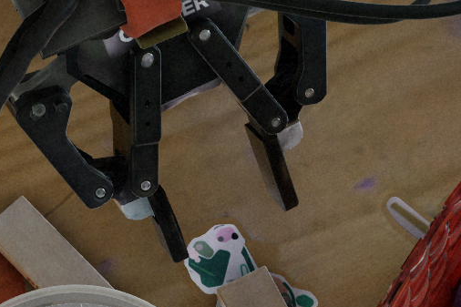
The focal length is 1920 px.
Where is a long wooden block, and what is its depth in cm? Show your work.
Location: (25, 250)
Endpoints: (27, 280), (67, 241)
Span in pixels = √((67 − 27)² + (280 − 241)²) = 56 px
Real span ≈ 2.6 cm
Depth = focal length × real span ÷ span in pixels = 1920 × 2.6 ÷ 56 = 89.1 cm
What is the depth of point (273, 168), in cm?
81.4
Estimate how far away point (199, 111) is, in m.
0.922
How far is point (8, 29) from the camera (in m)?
0.940
